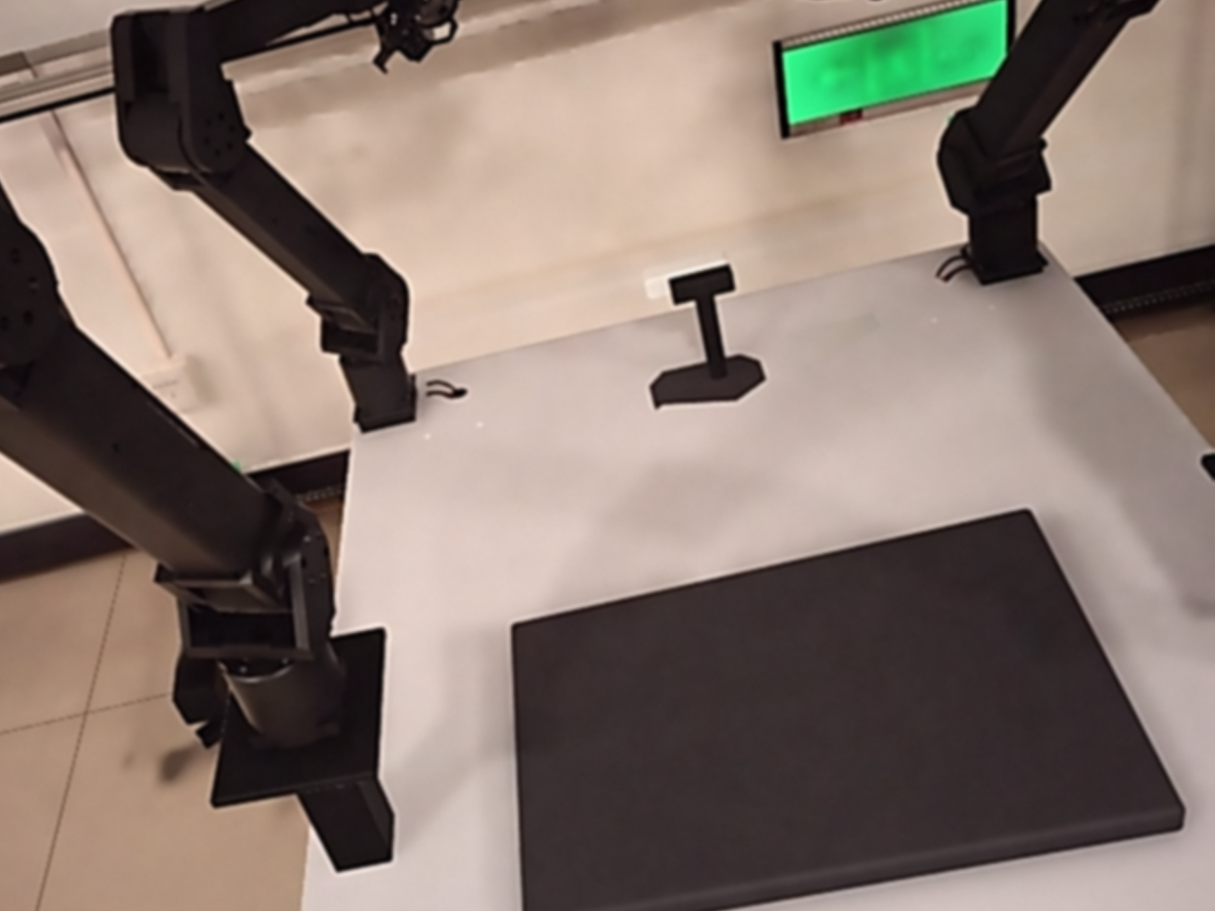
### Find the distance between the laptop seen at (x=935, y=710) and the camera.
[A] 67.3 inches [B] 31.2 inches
B

